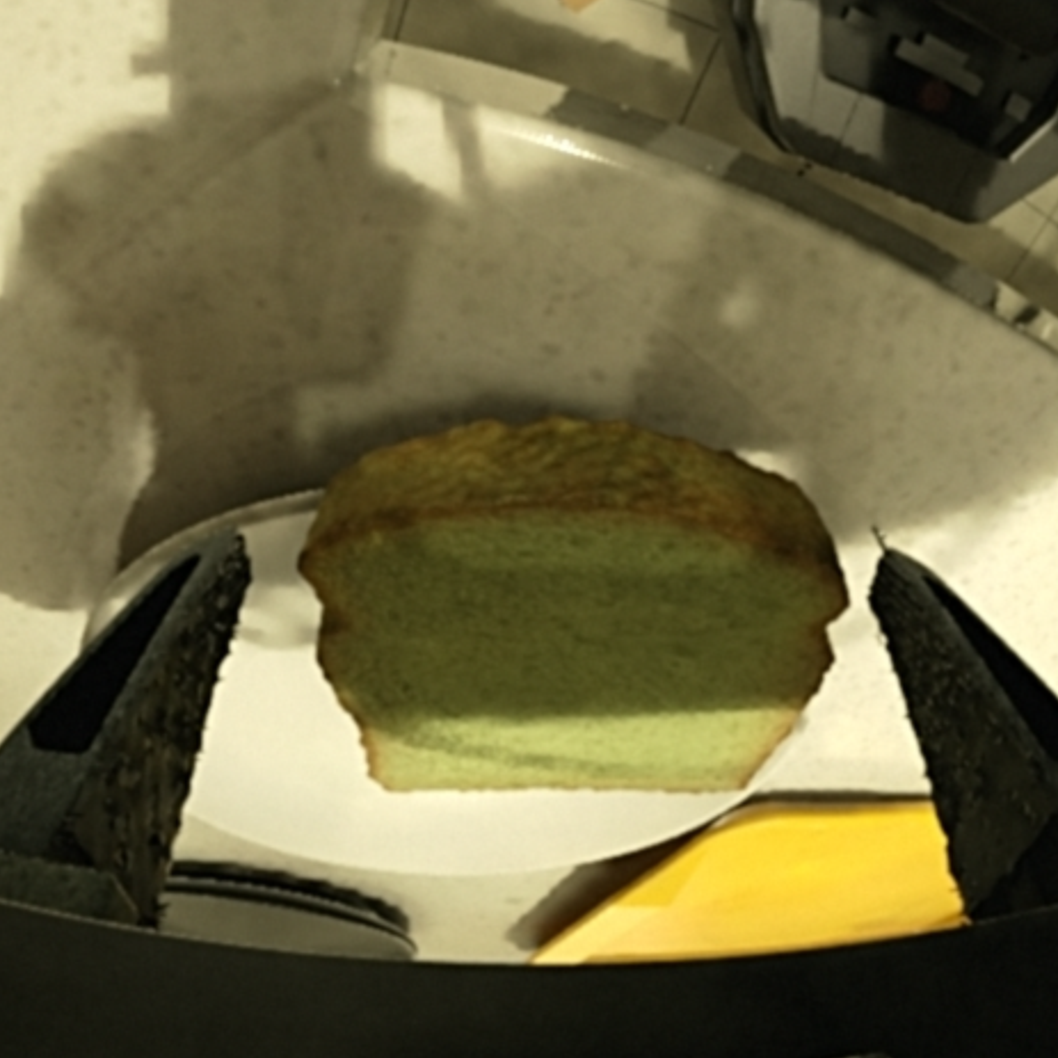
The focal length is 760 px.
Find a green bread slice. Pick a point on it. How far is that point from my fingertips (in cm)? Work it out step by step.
Where the fingertips would meet: at (570, 583), depth ≈ 11.8 cm
Green bread slice: at (508, 647), depth ≈ 13.6 cm
Ahead = object depth - fingertip depth = 13.6 - 11.8 = 1.8 cm
Right of the fingertips ≈ -1.0 cm
Down from the fingertips ≈ 1.2 cm
Distance = sqrt(ahead^2 + right^2 + down^2) = sqrt(1.8^2 + (-1.0)^2 + 1.2^2) = 2.4 cm
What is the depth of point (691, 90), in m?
0.787
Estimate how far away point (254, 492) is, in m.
0.152
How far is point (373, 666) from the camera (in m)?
0.143
